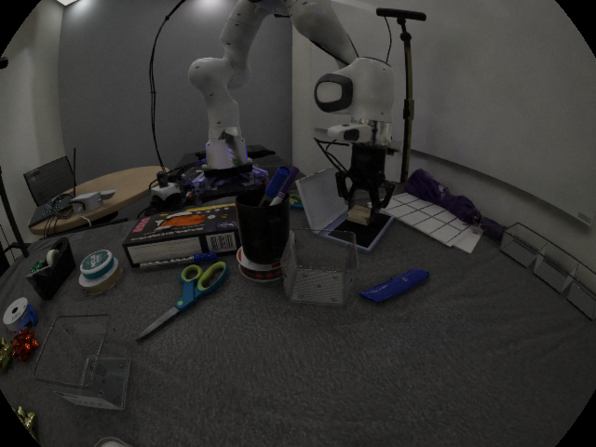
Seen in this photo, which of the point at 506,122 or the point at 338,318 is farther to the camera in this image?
the point at 506,122

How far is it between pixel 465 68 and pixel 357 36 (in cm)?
72.2

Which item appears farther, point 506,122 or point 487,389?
point 506,122

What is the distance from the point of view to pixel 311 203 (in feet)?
1.69

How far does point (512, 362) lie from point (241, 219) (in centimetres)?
45.3

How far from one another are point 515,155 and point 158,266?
91.3 cm

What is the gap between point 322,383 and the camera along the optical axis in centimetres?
21.8

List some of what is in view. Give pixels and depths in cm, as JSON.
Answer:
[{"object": "black glove box", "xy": [147, 245], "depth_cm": 38.3}, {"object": "white label sheets", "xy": [442, 230], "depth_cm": 51.1}, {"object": "purple umbrella", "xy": [457, 205], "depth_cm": 56.9}, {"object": "clear empty plastic container", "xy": [318, 255], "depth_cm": 38.6}, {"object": "small beige block", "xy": [362, 213], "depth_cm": 51.7}, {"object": "clear divided tray", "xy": [549, 271], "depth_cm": 28.3}]

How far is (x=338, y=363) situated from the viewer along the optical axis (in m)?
0.24

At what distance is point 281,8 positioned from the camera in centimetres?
46.2

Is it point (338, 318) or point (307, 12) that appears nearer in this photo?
point (338, 318)

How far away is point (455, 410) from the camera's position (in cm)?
15.9

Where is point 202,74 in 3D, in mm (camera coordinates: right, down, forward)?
(-285, -446, 562)

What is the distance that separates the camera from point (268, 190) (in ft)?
0.96

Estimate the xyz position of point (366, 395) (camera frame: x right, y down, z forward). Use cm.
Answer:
(7.4, 18.6, 19.9)

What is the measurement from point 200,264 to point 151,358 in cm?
21.2

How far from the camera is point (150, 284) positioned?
1.156 ft

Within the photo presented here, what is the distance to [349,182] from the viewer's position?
1420 mm
